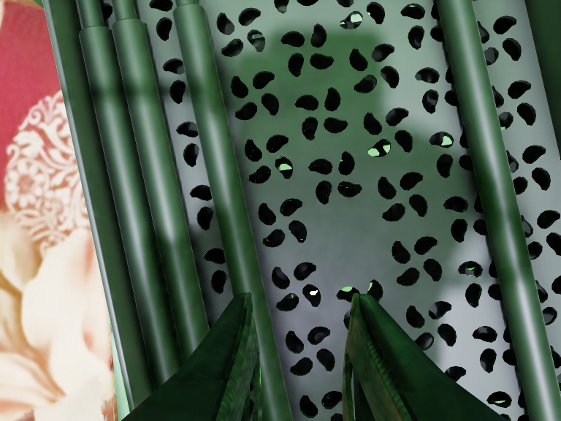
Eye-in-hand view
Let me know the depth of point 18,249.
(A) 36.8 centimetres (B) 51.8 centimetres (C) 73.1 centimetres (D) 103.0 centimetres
C
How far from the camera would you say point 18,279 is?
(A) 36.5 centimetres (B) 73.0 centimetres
B
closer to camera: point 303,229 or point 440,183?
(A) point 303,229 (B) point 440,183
B
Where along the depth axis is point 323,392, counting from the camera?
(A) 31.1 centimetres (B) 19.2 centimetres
B
